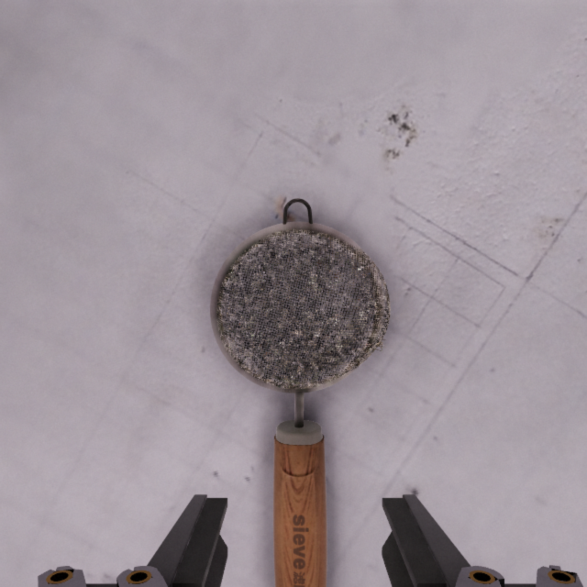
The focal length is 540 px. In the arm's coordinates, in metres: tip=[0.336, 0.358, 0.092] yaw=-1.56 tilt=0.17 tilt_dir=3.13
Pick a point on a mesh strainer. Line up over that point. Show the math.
Mesh strainer: pixel (292, 569)
Where the gripper would land: (303, 489)
Gap right in the picture ≈ -0.004 m
Gap up in the picture ≈ -0.037 m
Picture right, in the arm's axes = (cos(yaw), sin(yaw)) = (cos(-1.56), sin(-1.56)) = (0.011, -1.000)
Picture up, in the arm's axes = (-sin(yaw), cos(yaw)) = (1.000, 0.011)
Move = gap right × picture right + gap up × picture up = -0.004 × (0.011, -1.000) + (-0.037) × (1.000, 0.011) = (-0.037, 0.004) m
New position = tip + move = (0.336, 0.358) + (-0.037, 0.004) = (0.299, 0.362) m
Distance to move = √((-0.037)² + 0.004²) = 0.037 m
Lined up before the move (within 0.02 m)? 0.037 ≥ 0.02, so no
